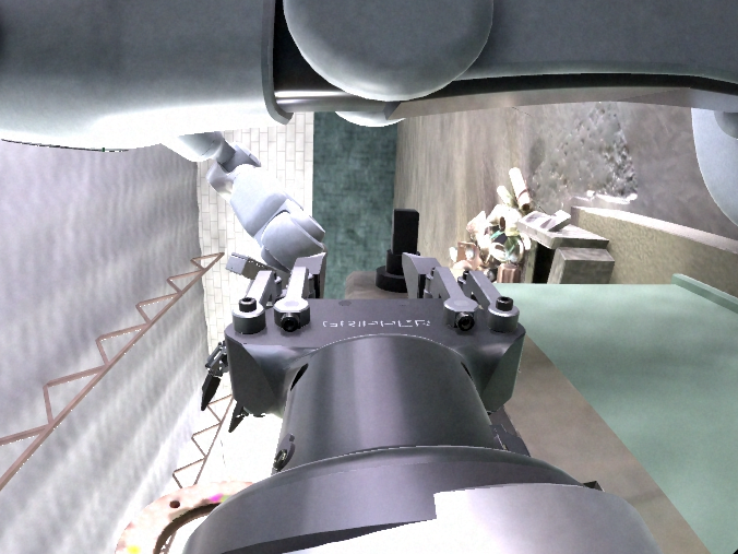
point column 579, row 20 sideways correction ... 17 centimetres to the right
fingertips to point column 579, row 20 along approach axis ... 7 centimetres
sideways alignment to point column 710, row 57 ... 32 centimetres to the right
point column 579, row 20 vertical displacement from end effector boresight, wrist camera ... 17 centimetres up
